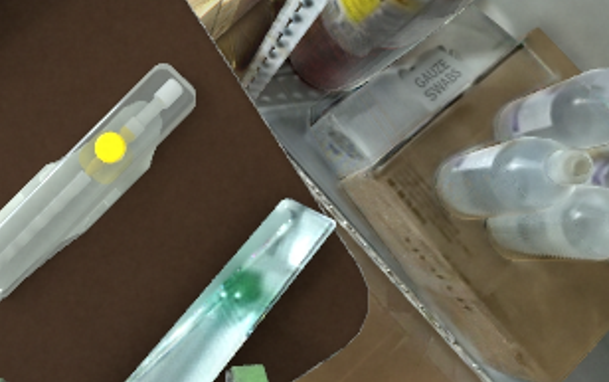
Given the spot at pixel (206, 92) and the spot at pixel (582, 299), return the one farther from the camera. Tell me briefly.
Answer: The spot at pixel (582, 299), by depth.
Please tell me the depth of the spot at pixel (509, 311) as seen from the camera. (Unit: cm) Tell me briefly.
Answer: Looks like 84.7 centimeters.
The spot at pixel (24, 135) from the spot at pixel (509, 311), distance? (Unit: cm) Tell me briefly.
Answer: About 70.9 centimeters, straight-line.
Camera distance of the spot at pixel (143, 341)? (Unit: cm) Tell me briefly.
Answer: Roughly 25.6 centimeters from the viewpoint.
